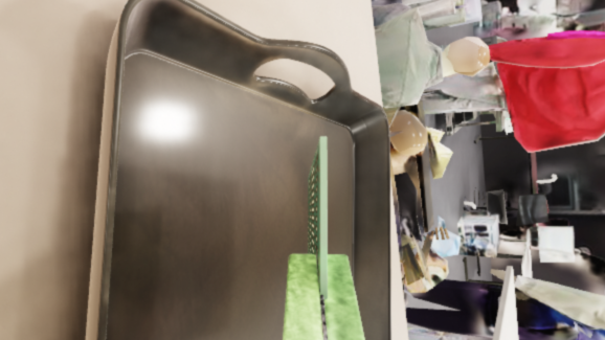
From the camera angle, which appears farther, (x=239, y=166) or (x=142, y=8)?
(x=239, y=166)

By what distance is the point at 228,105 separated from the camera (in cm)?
24.4

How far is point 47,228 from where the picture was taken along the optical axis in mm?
161

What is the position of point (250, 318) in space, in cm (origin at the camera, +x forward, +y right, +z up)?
(25.8, -3.0, -8.7)

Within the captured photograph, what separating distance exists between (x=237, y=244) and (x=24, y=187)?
11.8cm

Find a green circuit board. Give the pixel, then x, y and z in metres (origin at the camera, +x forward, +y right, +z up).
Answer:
[322, 188], at (0.095, 0.004, -0.004)

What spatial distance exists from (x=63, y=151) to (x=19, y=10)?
5.2cm

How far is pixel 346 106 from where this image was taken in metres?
0.343

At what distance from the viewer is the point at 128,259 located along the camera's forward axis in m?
0.186

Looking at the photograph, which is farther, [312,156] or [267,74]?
[312,156]

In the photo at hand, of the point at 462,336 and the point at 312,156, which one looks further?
the point at 462,336

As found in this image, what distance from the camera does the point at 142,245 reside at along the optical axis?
0.193 m

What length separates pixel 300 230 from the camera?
0.309 m

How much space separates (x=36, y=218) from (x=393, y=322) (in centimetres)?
40.3

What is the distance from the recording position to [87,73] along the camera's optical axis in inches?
6.86

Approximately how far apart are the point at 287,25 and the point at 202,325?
20.4cm

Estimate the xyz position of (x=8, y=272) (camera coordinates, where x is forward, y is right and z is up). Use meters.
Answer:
(0.150, -0.100, -0.035)

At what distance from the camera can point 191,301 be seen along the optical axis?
0.217 meters
